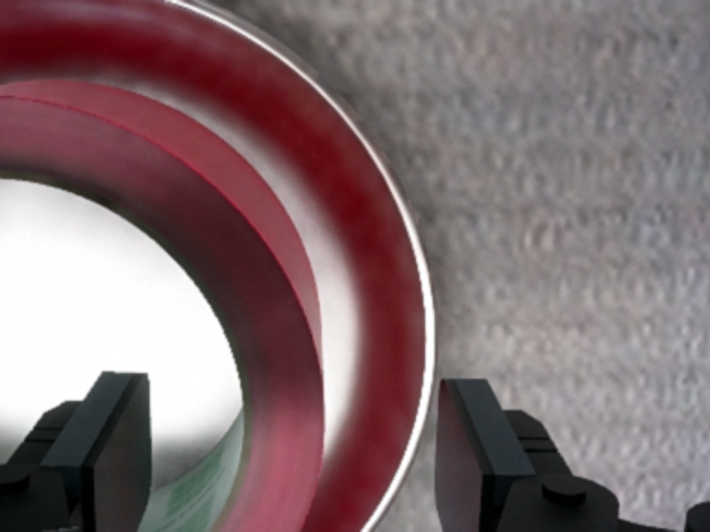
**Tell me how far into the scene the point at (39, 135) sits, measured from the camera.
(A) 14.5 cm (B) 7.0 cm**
(A) 14.5 cm

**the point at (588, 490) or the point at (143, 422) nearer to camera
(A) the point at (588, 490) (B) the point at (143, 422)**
(A) the point at (588, 490)

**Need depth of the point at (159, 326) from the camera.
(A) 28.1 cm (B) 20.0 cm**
(B) 20.0 cm

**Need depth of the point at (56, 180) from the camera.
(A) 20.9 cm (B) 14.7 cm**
(B) 14.7 cm

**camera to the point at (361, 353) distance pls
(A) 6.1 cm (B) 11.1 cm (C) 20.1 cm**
(C) 20.1 cm

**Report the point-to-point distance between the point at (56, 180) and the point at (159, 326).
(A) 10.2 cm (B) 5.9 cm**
(B) 5.9 cm

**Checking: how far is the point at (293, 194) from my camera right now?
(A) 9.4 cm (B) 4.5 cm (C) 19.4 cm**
(C) 19.4 cm

